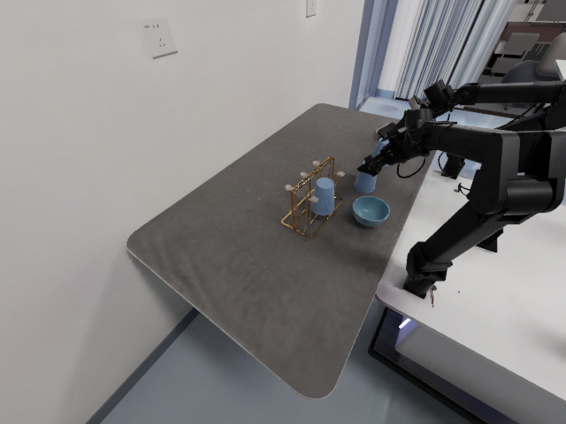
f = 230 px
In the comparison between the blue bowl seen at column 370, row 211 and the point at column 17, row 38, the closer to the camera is the point at column 17, row 38.
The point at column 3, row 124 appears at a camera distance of 482 mm.
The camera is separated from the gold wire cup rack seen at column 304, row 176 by 770 mm.
